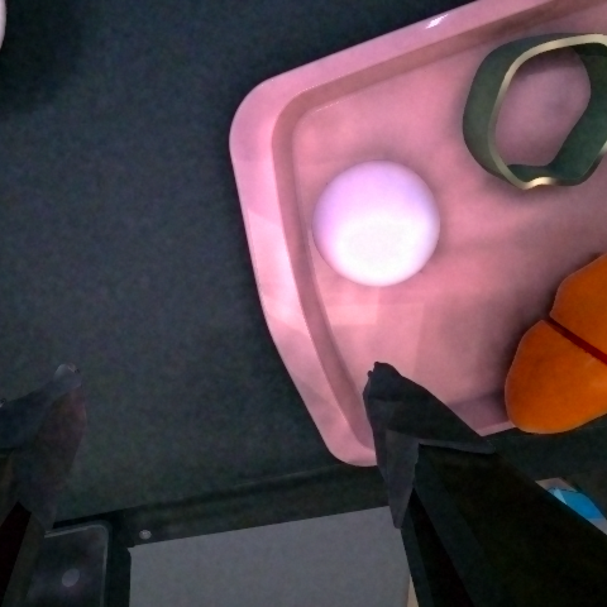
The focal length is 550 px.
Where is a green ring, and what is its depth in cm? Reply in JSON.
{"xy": [498, 65], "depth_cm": 15.1}
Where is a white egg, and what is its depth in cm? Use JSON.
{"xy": [400, 220], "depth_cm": 15.3}
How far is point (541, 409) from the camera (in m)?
0.19
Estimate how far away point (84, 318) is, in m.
0.19
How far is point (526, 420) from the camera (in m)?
0.20
